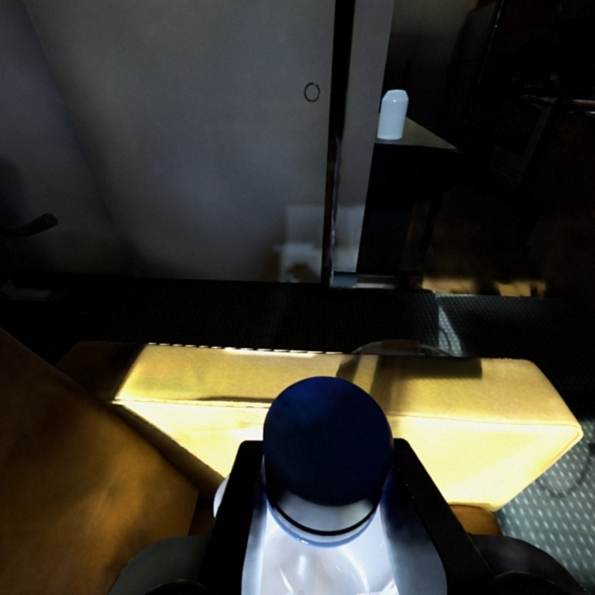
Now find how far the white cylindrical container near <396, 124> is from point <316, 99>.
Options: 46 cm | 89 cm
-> 46 cm
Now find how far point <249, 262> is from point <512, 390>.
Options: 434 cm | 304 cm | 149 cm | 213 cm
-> 149 cm
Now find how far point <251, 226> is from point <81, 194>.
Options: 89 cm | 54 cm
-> 89 cm
